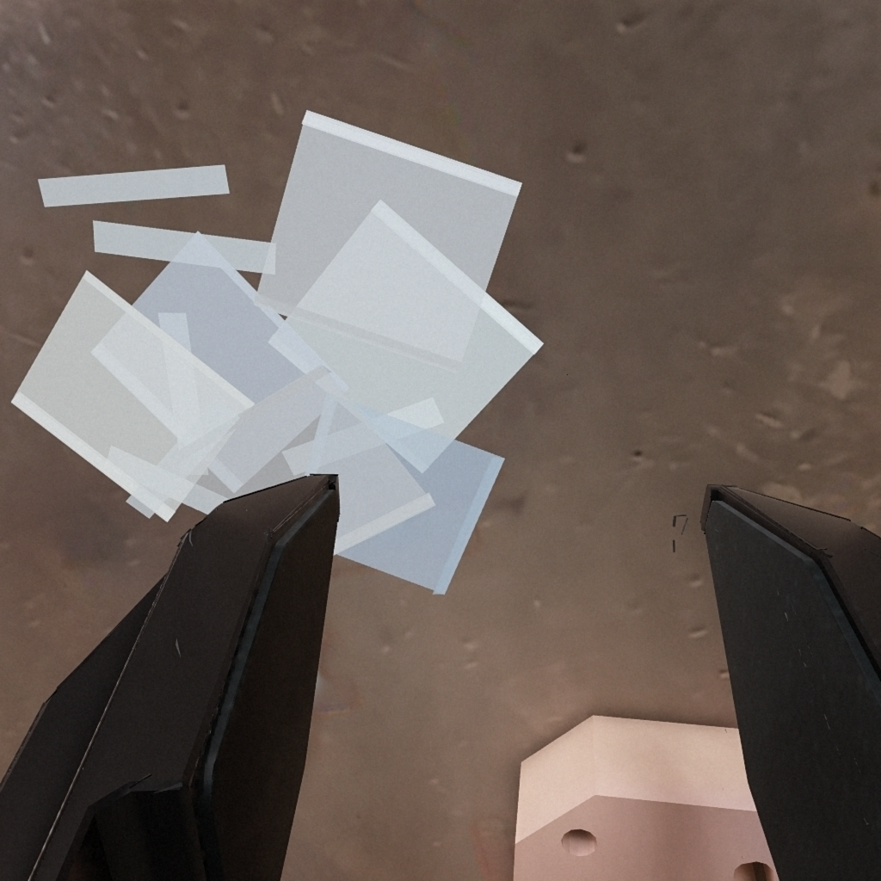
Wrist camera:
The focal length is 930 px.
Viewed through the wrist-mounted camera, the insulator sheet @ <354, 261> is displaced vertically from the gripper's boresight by 0.008 meters up.
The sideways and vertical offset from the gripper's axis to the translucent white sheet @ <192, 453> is 0.054 meters left and 0.024 meters down.
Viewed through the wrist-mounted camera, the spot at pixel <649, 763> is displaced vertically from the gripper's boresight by 0.082 meters down.
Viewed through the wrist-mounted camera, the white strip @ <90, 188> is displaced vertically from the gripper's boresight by 0.017 meters up.
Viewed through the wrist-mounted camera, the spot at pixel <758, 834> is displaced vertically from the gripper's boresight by 0.086 meters down.
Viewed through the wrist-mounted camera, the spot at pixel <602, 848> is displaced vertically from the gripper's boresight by 0.094 meters down.
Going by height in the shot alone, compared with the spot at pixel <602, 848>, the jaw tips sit higher.
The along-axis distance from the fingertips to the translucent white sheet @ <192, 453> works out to 0.047 meters.
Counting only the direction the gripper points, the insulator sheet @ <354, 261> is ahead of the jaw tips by 0.057 meters.
